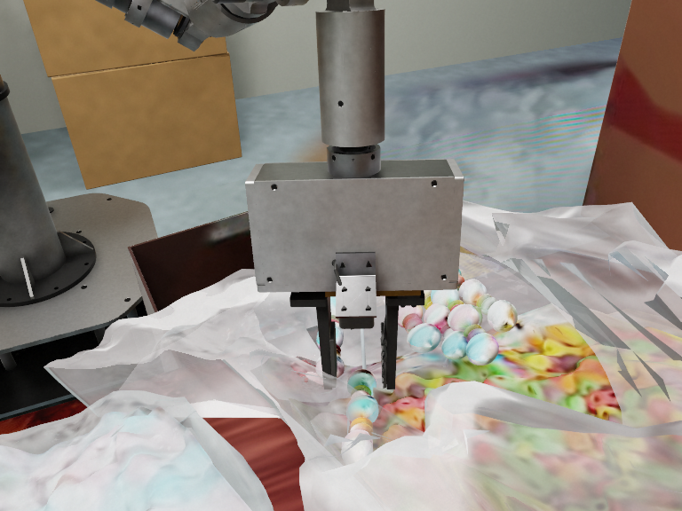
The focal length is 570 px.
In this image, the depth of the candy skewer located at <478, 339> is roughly 48.9 cm.
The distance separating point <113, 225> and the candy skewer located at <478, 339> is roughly 110.0 cm.
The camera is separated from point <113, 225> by 135.9 cm.
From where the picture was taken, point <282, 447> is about 51.0 cm away.
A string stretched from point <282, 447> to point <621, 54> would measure 57.3 cm.
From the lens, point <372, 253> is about 39.0 cm away.
